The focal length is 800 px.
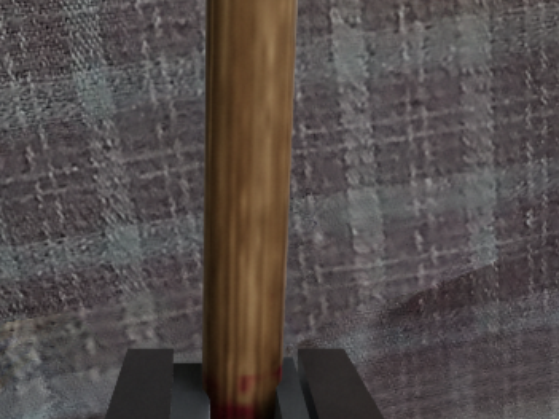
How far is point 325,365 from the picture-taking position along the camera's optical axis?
0.069 metres

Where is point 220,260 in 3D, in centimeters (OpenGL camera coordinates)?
(-0.4, -0.4, -5.9)

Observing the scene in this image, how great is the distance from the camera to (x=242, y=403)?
63mm

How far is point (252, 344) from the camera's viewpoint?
61mm

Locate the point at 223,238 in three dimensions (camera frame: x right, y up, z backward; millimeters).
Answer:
(-4, -2, -58)

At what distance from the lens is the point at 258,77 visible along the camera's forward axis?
0.178ft

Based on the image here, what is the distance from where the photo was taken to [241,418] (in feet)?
0.208

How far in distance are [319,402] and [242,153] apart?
2.1cm

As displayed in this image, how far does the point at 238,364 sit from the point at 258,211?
13 mm

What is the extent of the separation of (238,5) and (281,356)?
1.08 inches

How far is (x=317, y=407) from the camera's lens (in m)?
0.062

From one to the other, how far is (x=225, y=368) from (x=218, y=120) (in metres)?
0.020

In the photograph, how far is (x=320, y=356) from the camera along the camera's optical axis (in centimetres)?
7.0

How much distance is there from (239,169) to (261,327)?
13 millimetres

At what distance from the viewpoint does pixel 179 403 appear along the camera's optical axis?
62mm

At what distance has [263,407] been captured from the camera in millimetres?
64

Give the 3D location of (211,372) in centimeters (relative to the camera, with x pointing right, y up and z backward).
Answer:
(-0.5, -1.3, -6.2)
